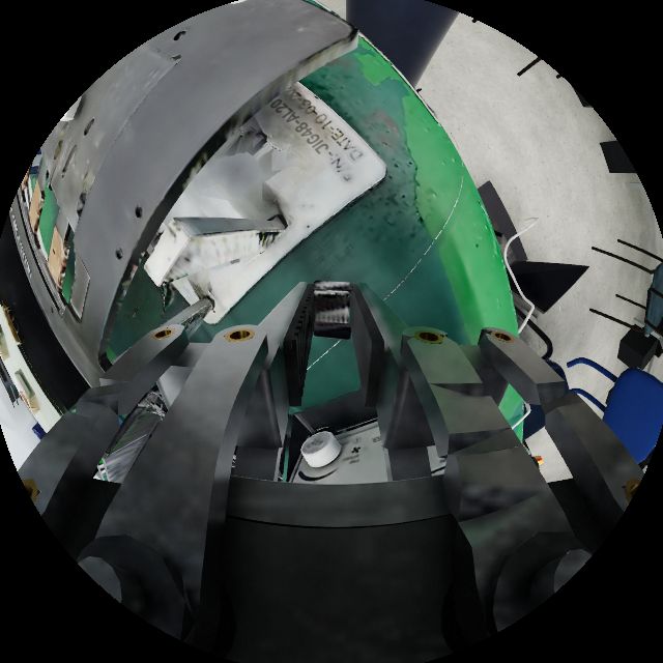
The real-world distance between point column 236, row 174 and point column 278, row 510 is approximately 0.17 m.
The actual distance between point column 290, row 295 and point column 392, row 316 is close to 0.04 m.
The scene depth at point column 392, row 316 is 0.07 m.
Going straight from point column 172, row 163 to point column 371, row 425 covers 0.19 m.
Seen from the camera, point column 172, row 163 lies at a depth of 0.03 m.
The distance between the lens and point column 278, row 510 is 0.02 m.
Looking at point column 333, row 318 and point column 290, row 295, the one further back is point column 333, row 318.
The nearer to the camera, of point column 236, row 174 and point column 371, row 425, is point column 236, row 174.
